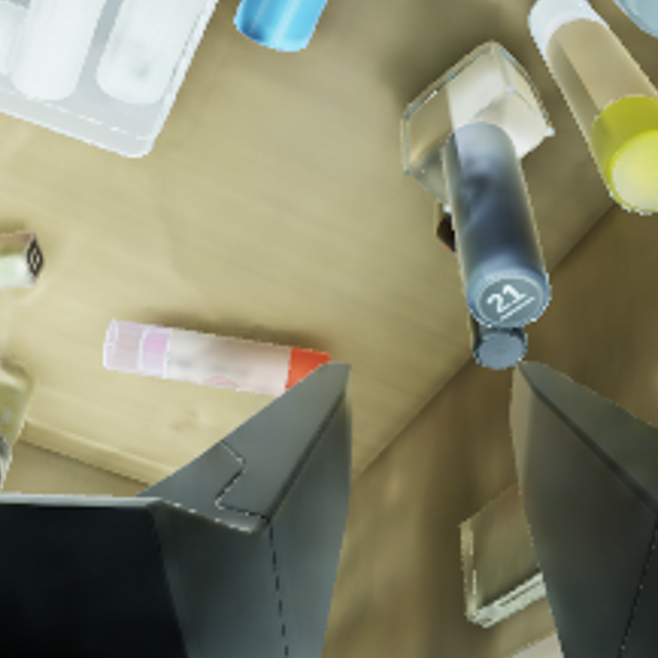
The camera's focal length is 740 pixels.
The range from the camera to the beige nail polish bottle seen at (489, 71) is 0.16 m.
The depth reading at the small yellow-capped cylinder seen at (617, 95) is 0.12 m.
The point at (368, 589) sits 0.25 m from the camera.
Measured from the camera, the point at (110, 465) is 0.30 m away.
